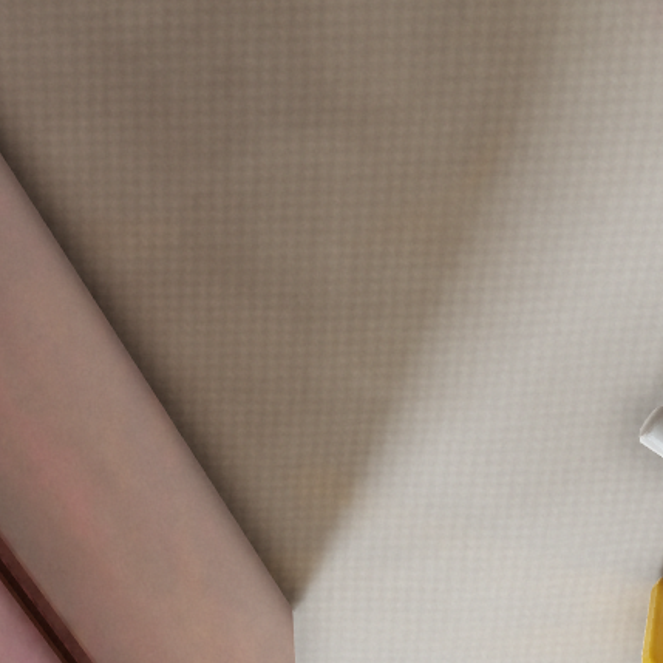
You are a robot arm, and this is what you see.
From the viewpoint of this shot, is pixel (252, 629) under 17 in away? Yep
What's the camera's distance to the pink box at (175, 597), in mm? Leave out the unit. 189
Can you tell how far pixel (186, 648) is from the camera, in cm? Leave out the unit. 18.6
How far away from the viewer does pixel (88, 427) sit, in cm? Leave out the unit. 18.6
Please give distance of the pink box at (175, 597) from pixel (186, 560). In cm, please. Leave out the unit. 0.9
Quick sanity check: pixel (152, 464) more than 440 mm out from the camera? Nope
